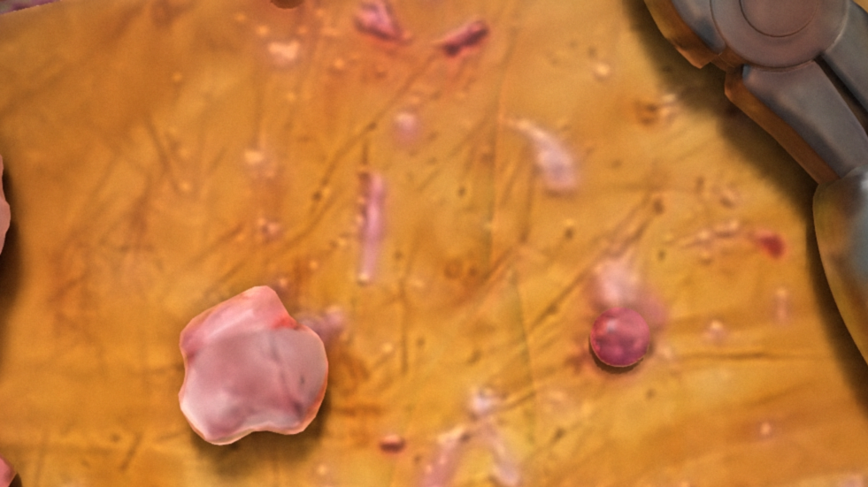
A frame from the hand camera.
Q1. Could you tell me the width of the small pink chicken scrap at [259, 345]?
A1. 28 mm

